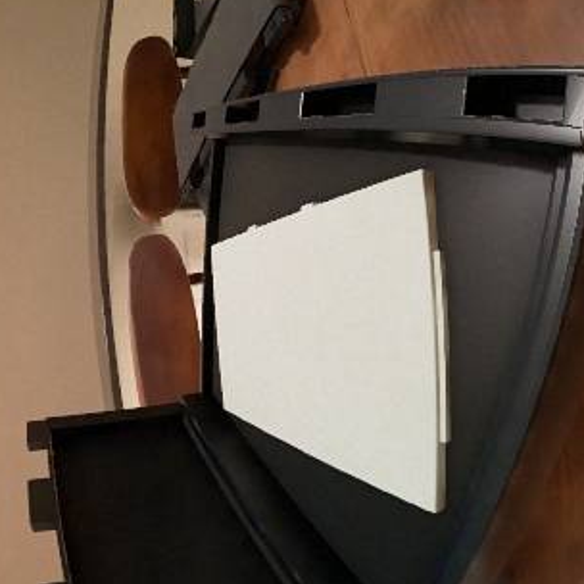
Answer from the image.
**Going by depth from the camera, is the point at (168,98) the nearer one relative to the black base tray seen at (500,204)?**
No

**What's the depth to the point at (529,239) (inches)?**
About 6.1in.

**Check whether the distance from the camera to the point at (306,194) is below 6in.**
No

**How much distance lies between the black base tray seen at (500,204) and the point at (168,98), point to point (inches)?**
They're about 33.0in apart.

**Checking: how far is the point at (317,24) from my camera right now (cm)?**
Roughly 41.6cm from the viewpoint.

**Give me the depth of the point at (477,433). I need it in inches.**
Depth: 7.0in.

